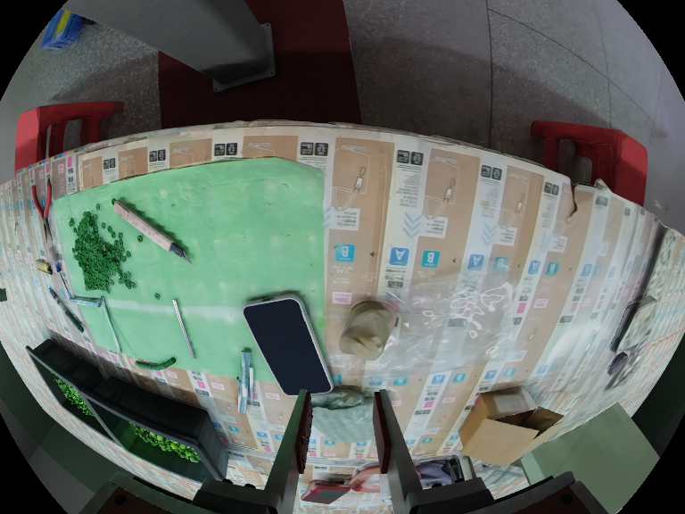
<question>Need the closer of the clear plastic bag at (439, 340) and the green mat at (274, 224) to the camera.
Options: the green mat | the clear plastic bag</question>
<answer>the green mat</answer>
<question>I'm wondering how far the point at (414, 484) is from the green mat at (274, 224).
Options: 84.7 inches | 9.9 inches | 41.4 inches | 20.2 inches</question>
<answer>9.9 inches</answer>
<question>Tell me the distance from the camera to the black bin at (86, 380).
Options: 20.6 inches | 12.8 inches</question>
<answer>12.8 inches</answer>
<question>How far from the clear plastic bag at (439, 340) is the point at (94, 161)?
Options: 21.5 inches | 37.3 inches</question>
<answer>21.5 inches</answer>
